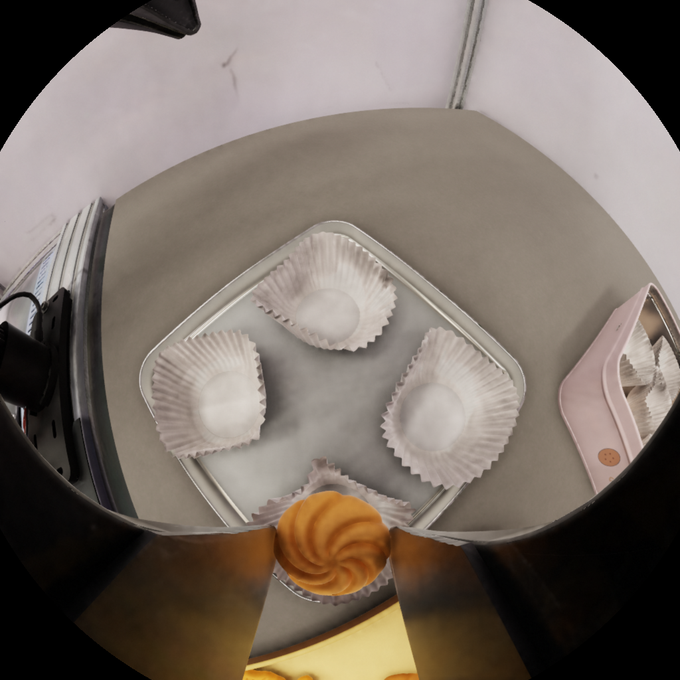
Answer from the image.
- Checking: how far is the orange scalloped cookie at (x=351, y=540) from my camera right now? I need it in inches.
- About 2.6 inches.
- Checking: how far is the white paper cup at (x=206, y=421) from my camera right now? I need it in inches.
- About 5.5 inches.
- Checking: how far is the spot at pixel (x=339, y=168) from my camera right now? I need it in inches.
- About 9.4 inches.
- Checking: how far is the spot at pixel (x=451, y=214) from my camera right now? I need it in inches.
- About 8.4 inches.
